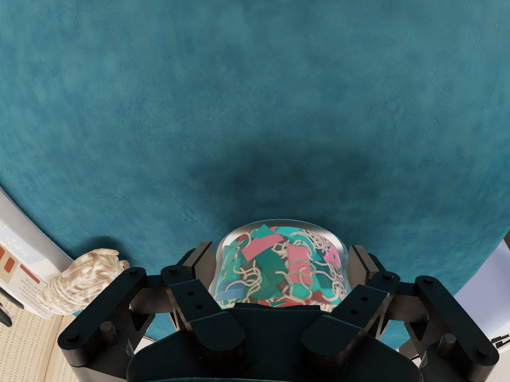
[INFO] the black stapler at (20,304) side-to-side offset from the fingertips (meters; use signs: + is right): -0.419
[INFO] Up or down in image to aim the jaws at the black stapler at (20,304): down
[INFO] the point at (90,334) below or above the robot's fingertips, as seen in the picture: below
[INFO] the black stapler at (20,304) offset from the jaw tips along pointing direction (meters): 0.038
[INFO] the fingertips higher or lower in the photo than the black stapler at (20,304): higher
